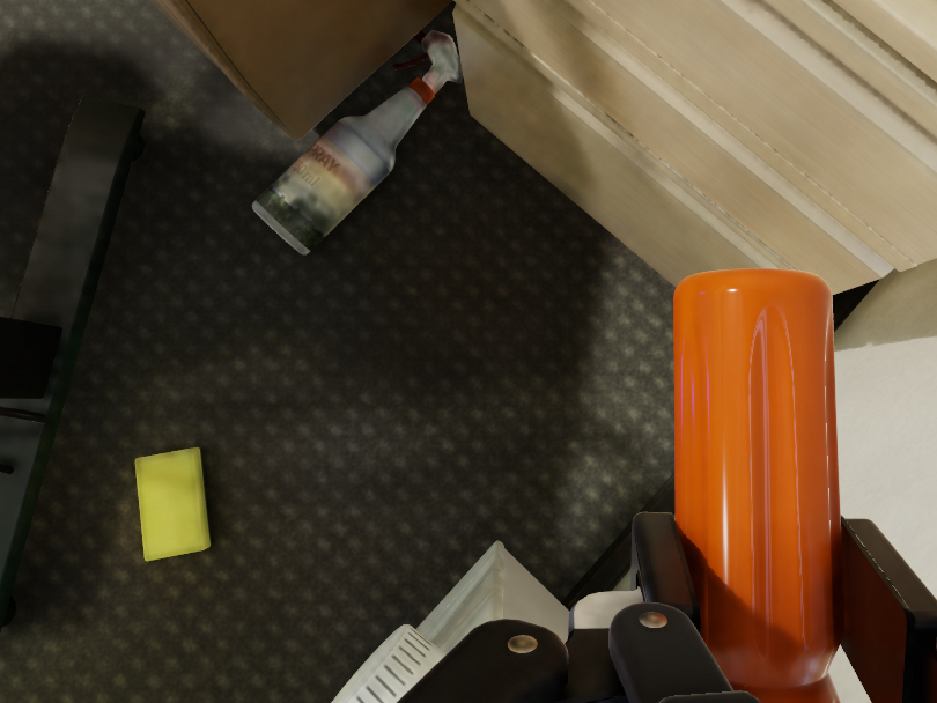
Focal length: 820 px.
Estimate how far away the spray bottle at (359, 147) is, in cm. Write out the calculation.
True size: about 30.8 cm
Endpoints: (276, 233), (456, 48)
Size in pixels = sqrt((456 - 276)^2 + (233 - 48)^2) = 258 px
Distance from the camera = focal length * true size / size in pixels = 820 * 30.8 / 258 = 97.9 cm
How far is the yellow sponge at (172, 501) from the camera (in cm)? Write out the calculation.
True size: about 11.3 cm
Endpoints: (167, 452), (178, 554)
Size in pixels = sqrt((178 - 167)^2 + (554 - 452)^2) = 103 px
Distance from the camera = focal length * true size / size in pixels = 820 * 11.3 / 103 = 90.0 cm
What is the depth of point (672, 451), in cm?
98.9
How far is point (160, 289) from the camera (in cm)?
98.9
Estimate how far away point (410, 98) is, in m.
0.984
